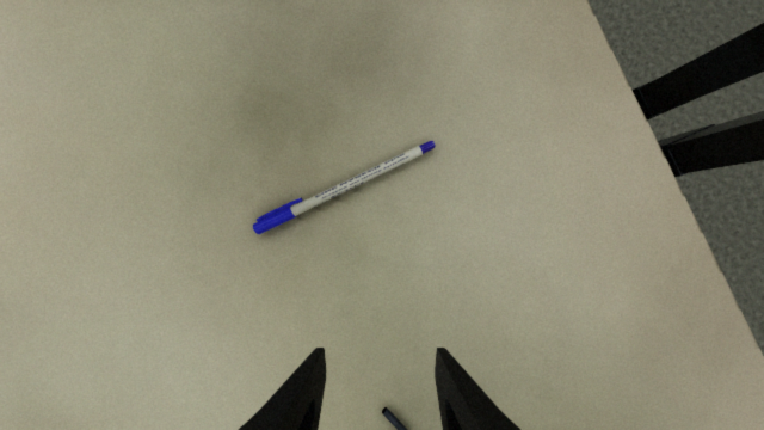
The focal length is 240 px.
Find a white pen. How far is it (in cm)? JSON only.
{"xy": [410, 157], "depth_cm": 19.4}
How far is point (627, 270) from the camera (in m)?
0.198
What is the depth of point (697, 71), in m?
0.288
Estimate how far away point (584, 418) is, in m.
0.193
